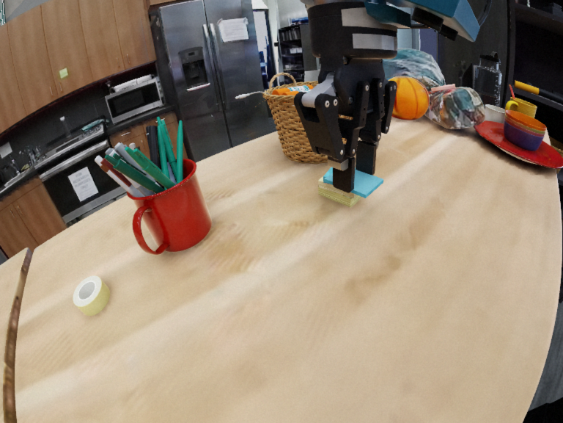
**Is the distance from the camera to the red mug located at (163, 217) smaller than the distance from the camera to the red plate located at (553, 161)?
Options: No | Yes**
Yes

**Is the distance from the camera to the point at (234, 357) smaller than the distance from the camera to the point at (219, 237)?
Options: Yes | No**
Yes

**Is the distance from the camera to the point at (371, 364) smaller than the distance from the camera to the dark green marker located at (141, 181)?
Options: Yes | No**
Yes

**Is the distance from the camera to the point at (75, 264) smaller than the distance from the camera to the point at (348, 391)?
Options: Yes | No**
No

